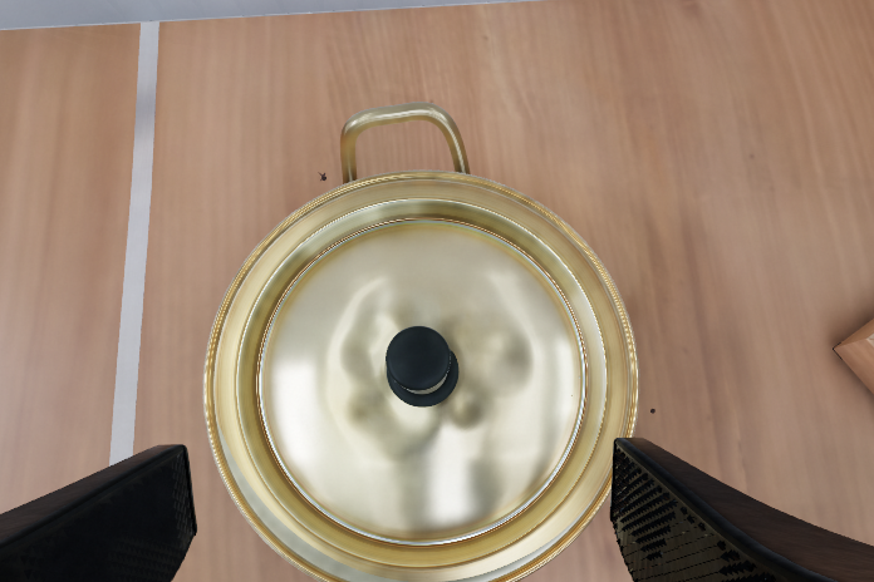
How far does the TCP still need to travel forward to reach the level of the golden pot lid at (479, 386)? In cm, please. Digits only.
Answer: 8.7
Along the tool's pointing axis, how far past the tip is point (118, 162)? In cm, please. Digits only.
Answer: 21.6
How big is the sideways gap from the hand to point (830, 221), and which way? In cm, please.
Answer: 22.0 right
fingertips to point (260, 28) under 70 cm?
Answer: Yes
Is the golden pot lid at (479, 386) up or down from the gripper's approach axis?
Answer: down
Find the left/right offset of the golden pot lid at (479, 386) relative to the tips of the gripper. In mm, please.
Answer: 20 right
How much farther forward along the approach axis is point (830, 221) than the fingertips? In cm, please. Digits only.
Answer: 20.1
